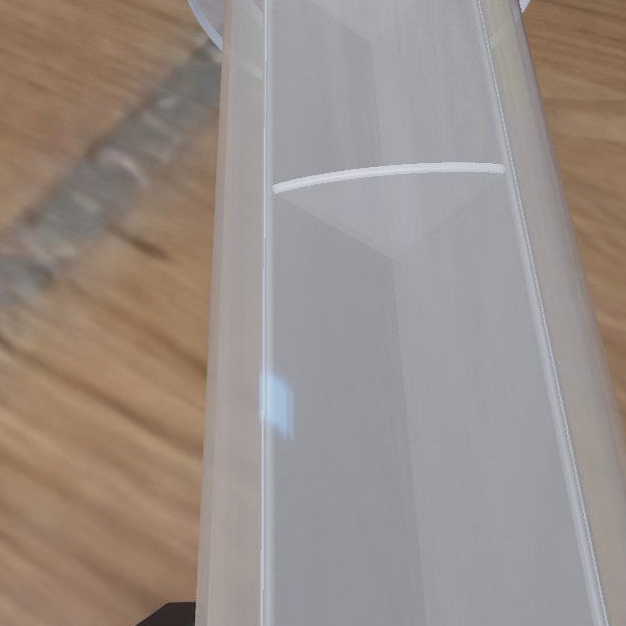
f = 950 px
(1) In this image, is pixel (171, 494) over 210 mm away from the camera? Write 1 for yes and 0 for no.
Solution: 0
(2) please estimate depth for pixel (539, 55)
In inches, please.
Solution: 8.8 in from the camera.
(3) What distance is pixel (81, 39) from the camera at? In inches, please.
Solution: 9.0 in from the camera.
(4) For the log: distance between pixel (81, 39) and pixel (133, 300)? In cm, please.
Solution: The distance is about 8.2 cm.
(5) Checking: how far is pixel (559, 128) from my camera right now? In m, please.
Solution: 0.208 m, roughly.
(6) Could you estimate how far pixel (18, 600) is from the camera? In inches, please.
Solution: It's roughly 5.6 in from the lens.
